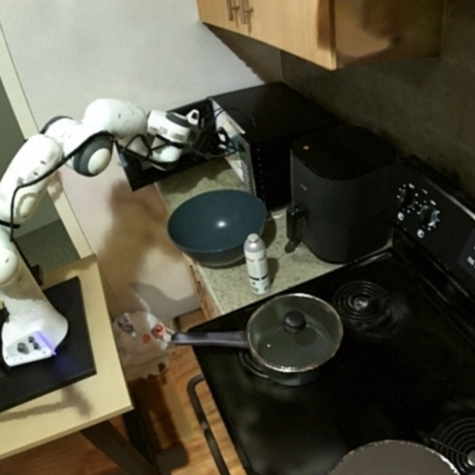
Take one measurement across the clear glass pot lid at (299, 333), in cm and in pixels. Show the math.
Physical size ≈ 19.6 cm
Edges: (246, 333), (342, 333)
Size in the image = 342 − 246 = 96 px
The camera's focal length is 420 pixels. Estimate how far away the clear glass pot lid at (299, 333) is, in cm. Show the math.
Depth = focal length × physical size ÷ size in the image = 420 × 19.6 ÷ 96 = 85.8 cm
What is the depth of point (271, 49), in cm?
143.4
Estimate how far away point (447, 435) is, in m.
0.742
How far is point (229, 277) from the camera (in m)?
1.184
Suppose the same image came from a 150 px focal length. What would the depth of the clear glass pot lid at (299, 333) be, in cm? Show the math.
Depth = focal length × physical size ÷ size in the image = 150 × 19.6 ÷ 96 = 30.6 cm
